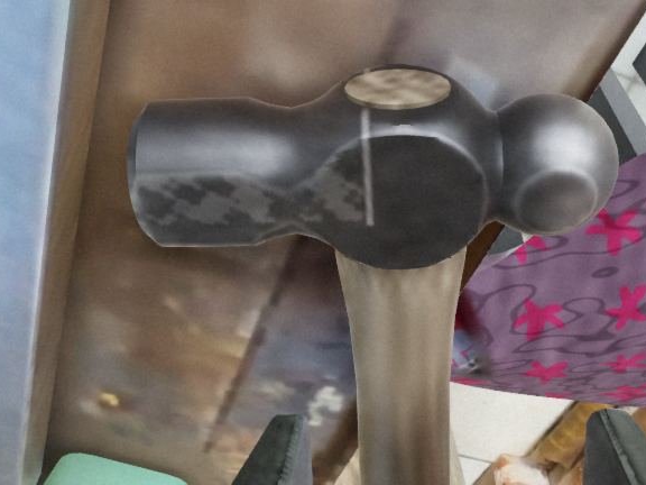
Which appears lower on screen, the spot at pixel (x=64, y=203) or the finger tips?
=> the finger tips
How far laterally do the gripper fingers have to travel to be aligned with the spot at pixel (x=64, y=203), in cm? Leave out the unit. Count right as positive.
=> -5.8
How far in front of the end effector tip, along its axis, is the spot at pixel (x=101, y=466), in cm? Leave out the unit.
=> 2.7
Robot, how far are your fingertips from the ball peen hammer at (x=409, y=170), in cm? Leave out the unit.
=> 4.3
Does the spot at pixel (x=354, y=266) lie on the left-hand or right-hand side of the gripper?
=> left
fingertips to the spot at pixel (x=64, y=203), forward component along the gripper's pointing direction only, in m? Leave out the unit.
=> 0.020
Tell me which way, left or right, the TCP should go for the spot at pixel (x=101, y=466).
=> left
